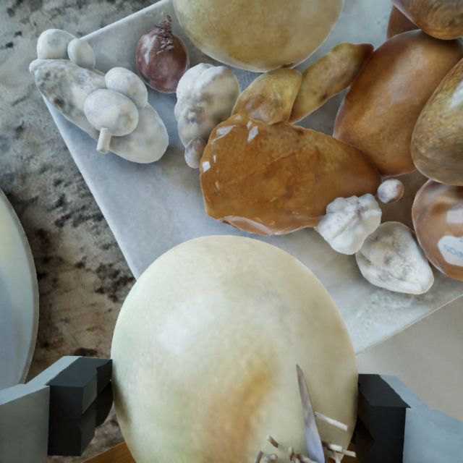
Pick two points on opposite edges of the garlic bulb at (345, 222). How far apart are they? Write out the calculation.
True size ≈ 3.9 cm
Edges: (329, 244), (370, 193)
Apparent size = √((370 − 329)² + (244 − 193)²) = 65 px
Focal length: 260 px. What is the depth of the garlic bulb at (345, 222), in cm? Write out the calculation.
Distance = focal length × true size ÷ apparent size = 260 × 3.9 ÷ 65 = 15.6 cm
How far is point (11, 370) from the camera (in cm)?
17.4
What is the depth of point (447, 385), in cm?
42.3
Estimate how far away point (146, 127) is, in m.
0.157
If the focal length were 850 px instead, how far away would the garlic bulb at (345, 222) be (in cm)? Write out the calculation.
Distance = focal length × true size ÷ apparent size = 850 × 3.9 ÷ 65 = 51.0 cm
